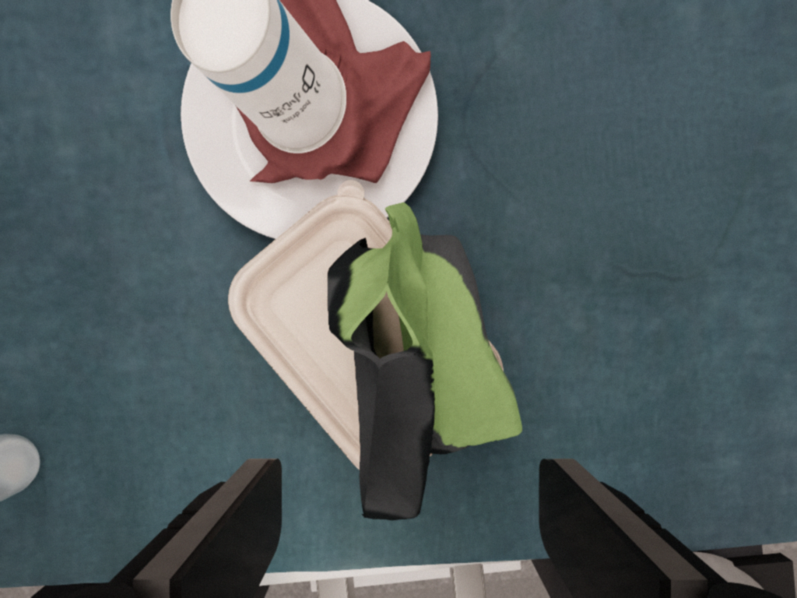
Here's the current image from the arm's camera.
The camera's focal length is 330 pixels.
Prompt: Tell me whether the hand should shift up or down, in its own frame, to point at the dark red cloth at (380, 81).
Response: up

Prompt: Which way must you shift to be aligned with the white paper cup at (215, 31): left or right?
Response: left

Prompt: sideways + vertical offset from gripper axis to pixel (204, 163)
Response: 6.1 inches left, 6.1 inches up

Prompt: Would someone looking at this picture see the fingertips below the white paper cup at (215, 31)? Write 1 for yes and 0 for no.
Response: 1

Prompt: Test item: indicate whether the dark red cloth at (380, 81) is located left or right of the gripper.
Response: left

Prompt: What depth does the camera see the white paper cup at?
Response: around 6.3 inches

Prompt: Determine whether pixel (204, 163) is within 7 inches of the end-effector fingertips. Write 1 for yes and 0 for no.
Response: 0

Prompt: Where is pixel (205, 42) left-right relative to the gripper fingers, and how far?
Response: 3.8 inches left

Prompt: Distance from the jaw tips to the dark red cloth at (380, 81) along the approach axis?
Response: around 6.7 inches

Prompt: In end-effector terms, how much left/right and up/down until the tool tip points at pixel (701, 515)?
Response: 10.0 inches right, 5.3 inches down

